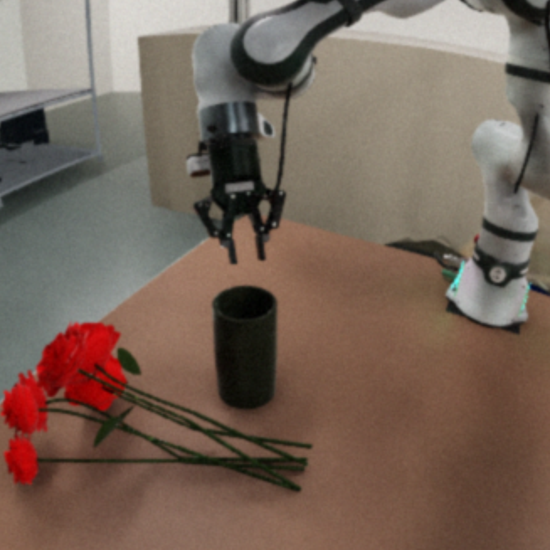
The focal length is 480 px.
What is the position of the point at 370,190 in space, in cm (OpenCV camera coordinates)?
(49.9, -44.9, 246.2)

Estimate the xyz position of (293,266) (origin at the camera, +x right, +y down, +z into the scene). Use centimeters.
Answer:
(4.2, -1.9, 109.3)

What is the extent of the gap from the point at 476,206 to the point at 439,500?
192.4 centimetres

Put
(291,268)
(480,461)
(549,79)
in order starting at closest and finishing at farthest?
(480,461) → (549,79) → (291,268)

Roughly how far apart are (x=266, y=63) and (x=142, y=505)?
0.58 metres

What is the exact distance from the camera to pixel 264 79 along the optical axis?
57.1cm

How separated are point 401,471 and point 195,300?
21.25 inches

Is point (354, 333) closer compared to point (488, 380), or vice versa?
point (488, 380)

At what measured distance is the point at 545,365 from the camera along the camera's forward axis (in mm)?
806

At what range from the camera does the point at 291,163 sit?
2596mm

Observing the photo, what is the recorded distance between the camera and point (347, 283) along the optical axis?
103.5cm

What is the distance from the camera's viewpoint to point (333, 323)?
90.6 centimetres

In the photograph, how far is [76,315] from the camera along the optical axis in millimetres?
2159

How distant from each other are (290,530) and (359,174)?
2.15 metres

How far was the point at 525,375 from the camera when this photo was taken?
0.78 metres

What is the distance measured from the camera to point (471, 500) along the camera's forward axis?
1.835 feet

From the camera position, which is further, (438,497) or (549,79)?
(549,79)
